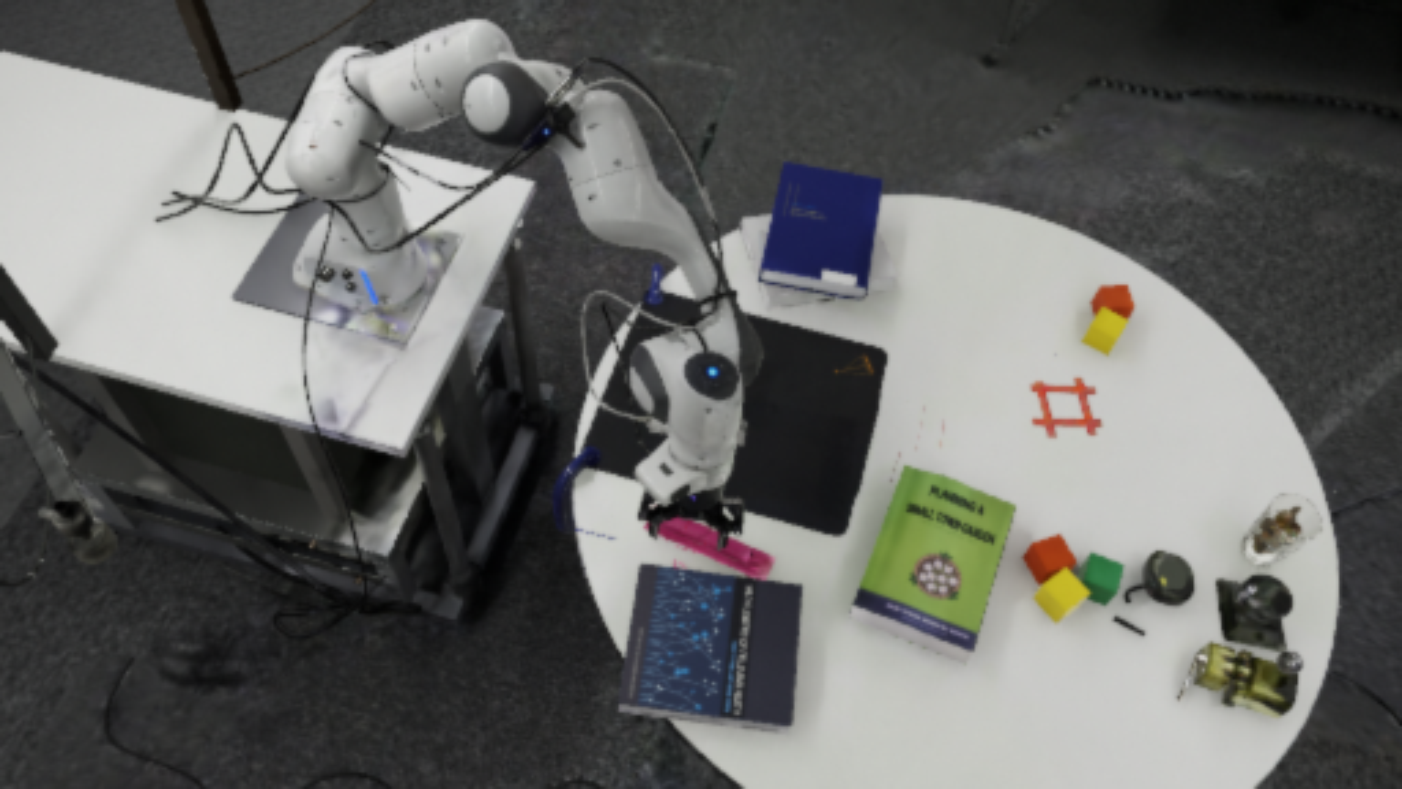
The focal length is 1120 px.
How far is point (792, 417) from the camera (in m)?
1.808
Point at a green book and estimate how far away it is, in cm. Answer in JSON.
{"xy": [946, 598], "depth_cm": 159.9}
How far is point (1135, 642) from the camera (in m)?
1.626
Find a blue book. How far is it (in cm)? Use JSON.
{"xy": [831, 261], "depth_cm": 189.5}
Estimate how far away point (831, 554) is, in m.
1.679
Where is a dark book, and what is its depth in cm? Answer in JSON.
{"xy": [748, 653], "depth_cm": 153.7}
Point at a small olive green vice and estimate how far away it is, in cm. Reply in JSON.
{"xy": [1271, 678], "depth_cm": 153.7}
